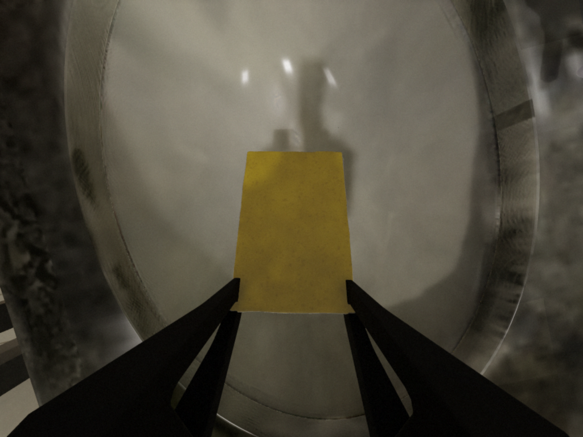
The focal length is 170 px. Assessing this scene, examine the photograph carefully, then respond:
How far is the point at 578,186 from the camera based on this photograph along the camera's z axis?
0.320 feet

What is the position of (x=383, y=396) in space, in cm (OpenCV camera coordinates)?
(3.8, 7.4, 7.0)

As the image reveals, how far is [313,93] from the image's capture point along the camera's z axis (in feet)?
0.686

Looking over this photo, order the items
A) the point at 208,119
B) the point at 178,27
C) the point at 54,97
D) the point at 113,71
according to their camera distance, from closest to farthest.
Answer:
the point at 54,97 < the point at 113,71 < the point at 178,27 < the point at 208,119

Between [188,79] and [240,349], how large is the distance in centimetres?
26.2

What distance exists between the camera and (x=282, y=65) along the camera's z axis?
0.648 ft

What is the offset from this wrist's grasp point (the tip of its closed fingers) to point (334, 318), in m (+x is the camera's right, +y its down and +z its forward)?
(0.047, 0.071, 0.081)

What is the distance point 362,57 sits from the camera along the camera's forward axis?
17.1 centimetres

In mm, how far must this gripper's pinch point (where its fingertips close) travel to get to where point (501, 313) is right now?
133

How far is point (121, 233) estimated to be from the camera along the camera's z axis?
0.405ft

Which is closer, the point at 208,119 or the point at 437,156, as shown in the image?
the point at 437,156

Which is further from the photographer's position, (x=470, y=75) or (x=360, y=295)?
(x=470, y=75)

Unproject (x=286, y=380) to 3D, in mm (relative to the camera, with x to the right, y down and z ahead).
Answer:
(-4, 139, 144)

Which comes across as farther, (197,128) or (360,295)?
(197,128)

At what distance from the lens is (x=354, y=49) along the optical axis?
0.559ft

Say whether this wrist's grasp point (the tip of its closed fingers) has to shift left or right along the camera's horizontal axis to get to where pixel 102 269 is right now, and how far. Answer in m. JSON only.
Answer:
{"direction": "left", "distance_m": 0.119}

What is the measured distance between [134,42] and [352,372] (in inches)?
12.75

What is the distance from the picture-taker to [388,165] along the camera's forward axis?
195 mm

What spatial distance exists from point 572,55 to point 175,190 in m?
0.291

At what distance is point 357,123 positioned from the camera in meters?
0.205

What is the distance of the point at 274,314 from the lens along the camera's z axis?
0.186 m

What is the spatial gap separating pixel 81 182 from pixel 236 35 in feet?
0.638

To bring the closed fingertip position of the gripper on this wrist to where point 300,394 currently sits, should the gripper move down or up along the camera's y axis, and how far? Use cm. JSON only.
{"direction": "down", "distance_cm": 10.4}

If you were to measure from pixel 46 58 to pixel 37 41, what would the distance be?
0.036 feet

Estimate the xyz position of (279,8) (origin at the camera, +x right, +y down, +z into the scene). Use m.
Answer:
(-0.012, -0.206, 0.166)

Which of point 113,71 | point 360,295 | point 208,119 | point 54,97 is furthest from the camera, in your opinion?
point 208,119

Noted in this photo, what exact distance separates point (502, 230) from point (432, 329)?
0.090 meters
